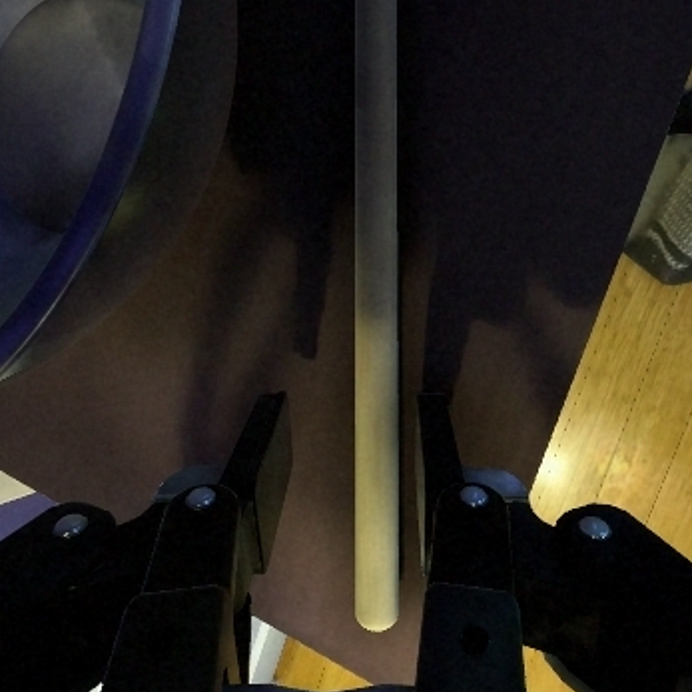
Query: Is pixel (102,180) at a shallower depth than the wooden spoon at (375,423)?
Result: Yes.
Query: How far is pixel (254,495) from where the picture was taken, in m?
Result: 0.102 m.
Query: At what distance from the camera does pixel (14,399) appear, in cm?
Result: 19.7 cm.
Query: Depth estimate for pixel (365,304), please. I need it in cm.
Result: 13.9 cm.
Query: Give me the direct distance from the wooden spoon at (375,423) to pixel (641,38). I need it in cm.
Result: 11.2 cm.
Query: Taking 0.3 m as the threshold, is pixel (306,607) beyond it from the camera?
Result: No.
